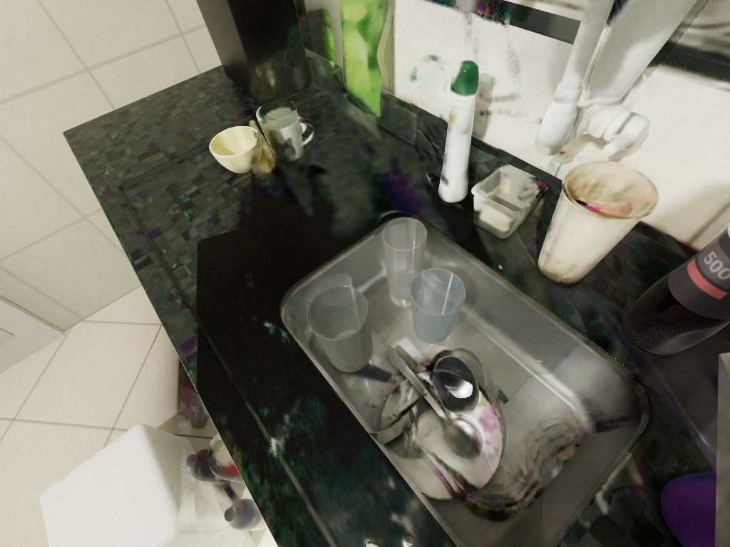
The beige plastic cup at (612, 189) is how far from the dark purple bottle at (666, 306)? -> Around 15.6 cm
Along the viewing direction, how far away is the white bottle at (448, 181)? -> Around 59.6 cm
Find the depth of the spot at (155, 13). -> Around 120.6 cm
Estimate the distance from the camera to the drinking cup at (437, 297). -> Around 62.2 cm
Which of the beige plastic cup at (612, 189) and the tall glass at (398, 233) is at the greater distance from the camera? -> The tall glass
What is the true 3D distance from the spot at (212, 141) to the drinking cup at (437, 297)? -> Around 54.9 cm
